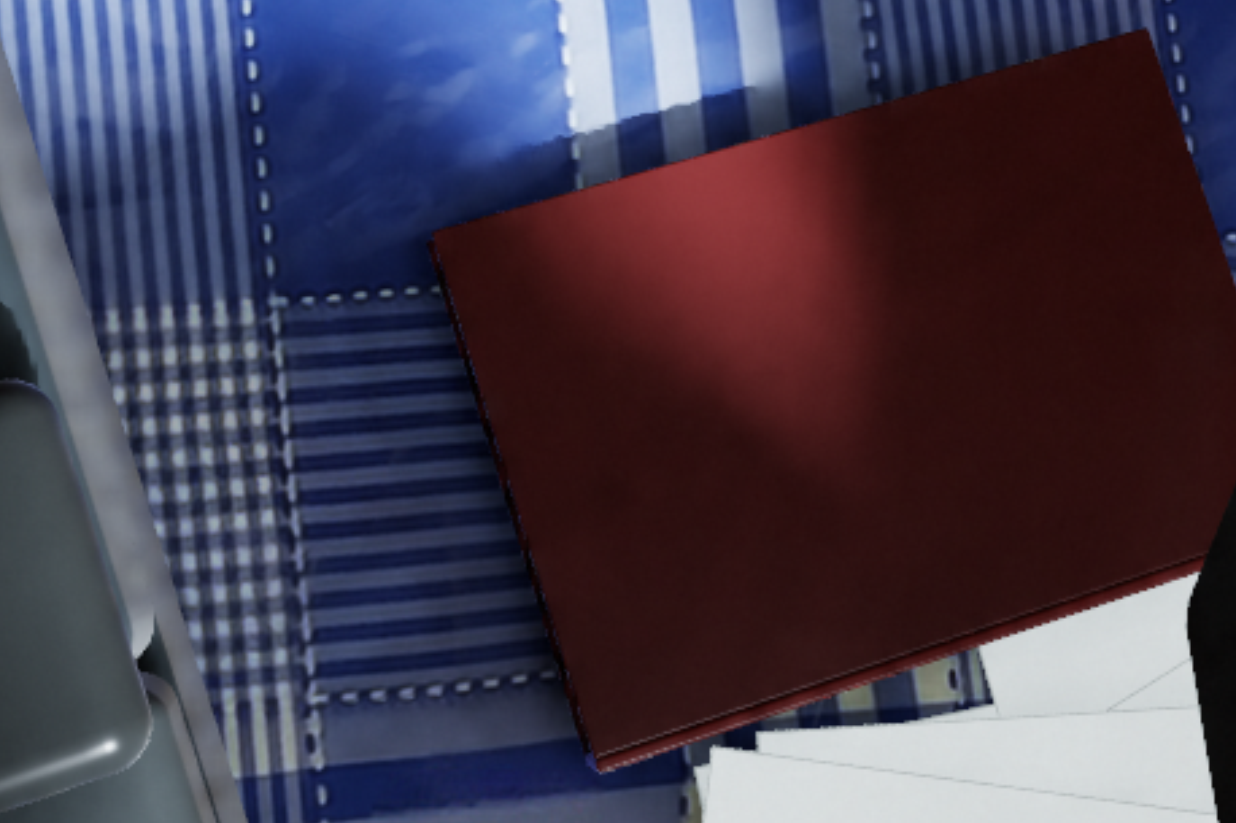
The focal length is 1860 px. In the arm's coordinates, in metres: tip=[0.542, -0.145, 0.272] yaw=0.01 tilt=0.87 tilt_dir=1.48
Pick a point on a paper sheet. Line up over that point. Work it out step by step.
Paper sheet: at (989, 754)
Going straight down, the gripper lands at: (306, 546)
Gap right in the image: about 0.132 m
Gap up in the image: about -0.039 m
Image right, in the arm's axes = (cos(yaw), sin(yaw)) = (cos(0.01), sin(0.01)) = (1.000, 0.010)
Image up, in the arm's axes = (-sin(yaw), cos(yaw)) = (-0.010, 1.000)
Move = gap right * image right + gap up * image up = 0.132 * (1.000, 0.010) + (-0.039) * (-0.010, 1.000) = (0.132, -0.038) m
New position = tip + move = (0.542, -0.145) + (0.132, -0.038) = (0.674, -0.183) m
Distance to move = sqrt(0.132^2 + (-0.038)^2) = 0.137 m
Already lined up (within 0.02 m)? 0.137 >= 0.02, so no
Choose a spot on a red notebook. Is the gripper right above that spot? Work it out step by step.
Red notebook: at (843, 411)
Going straight down, the gripper lands at: (306, 546)
Gap right in the image: about 0.101 m
Gap up in the image: about 0.026 m
Image right, in the arm's axes = (cos(yaw), sin(yaw)) = (cos(0.01), sin(0.01)) = (1.000, 0.010)
Image up, in the arm's axes = (-sin(yaw), cos(yaw)) = (-0.010, 1.000)
Move = gap right * image right + gap up * image up = 0.101 * (1.000, 0.010) + 0.026 * (-0.010, 1.000) = (0.101, 0.027) m
New position = tip + move = (0.542, -0.145) + (0.101, 0.027) = (0.643, -0.118) m
Distance to move = sqrt(0.101^2 + 0.027^2) = 0.105 m
Lined up (within 0.02 m)? 0.105 >= 0.02, so no
